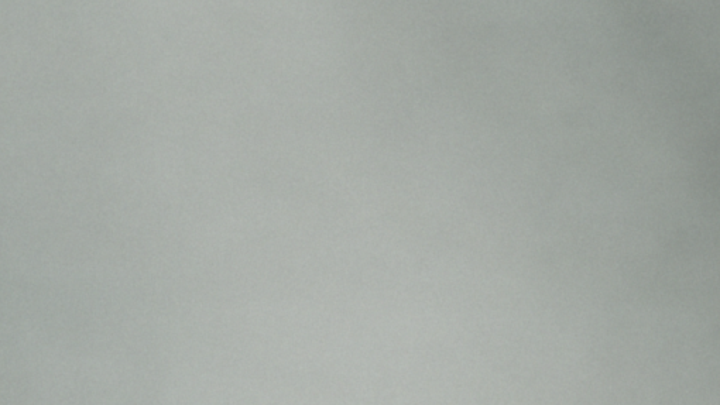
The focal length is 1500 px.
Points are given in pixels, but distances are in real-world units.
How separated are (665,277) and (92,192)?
0.09 m

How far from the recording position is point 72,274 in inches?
9.14

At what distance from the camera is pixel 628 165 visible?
238 millimetres

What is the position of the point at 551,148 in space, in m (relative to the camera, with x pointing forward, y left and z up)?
(0.241, -0.031, 0.009)

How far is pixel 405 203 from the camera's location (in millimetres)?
236

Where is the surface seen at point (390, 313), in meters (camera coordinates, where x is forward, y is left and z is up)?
(0.224, -0.005, -0.017)

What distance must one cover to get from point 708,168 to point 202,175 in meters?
0.08

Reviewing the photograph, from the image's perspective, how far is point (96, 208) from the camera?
0.24 metres

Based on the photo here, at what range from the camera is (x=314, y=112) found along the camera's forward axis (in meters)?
0.25

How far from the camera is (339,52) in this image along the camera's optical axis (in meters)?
0.26

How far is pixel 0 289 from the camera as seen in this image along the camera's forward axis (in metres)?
0.23

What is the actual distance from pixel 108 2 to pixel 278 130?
0.139 ft

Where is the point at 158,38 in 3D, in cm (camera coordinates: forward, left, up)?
(26.0, 3.4, 2.8)

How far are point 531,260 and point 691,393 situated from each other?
0.106 feet

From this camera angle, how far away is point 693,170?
0.778 ft

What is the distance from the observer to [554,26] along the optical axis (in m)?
0.26

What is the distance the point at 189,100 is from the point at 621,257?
0.250ft
